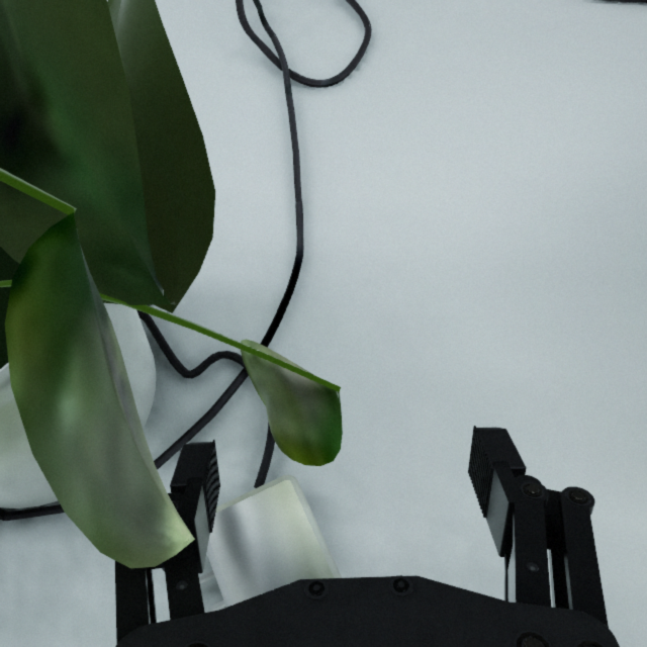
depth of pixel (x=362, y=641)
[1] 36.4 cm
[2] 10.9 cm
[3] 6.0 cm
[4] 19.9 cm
[2]
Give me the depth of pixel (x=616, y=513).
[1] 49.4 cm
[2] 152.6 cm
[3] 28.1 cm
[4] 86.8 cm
[3]
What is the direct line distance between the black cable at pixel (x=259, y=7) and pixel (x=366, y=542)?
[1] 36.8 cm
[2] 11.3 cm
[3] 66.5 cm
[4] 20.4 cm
[1]
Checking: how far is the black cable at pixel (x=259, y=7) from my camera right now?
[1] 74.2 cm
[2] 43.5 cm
[2]
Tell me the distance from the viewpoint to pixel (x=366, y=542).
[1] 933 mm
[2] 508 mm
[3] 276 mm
[3]
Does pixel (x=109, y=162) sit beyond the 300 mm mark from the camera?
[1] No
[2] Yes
[1]
